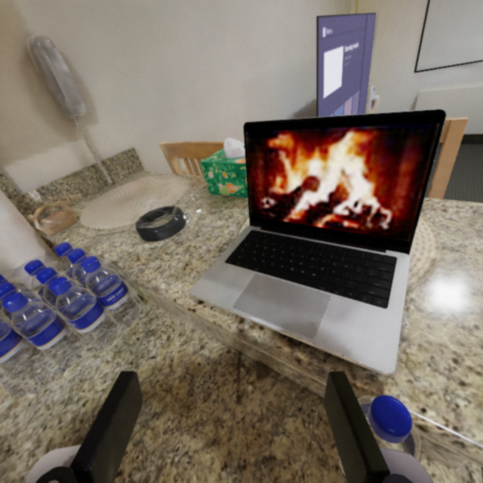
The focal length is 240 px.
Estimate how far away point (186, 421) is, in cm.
38.9
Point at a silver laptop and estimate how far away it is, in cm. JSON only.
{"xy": [341, 204], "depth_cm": 43.2}
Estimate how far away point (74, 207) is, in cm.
89.9
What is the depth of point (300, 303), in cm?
36.6
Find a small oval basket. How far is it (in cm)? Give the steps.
Pixel: (66, 217)
Opposite edges: (50, 203), (59, 232)
Span in pixels = sqrt((59 - 50)^2 + (232 - 203)^2) = 30 px
Physical span: about 9.3 cm
Distance = focal length * physical span / span in pixels = 240 * 9.3 / 30 = 74.4 cm
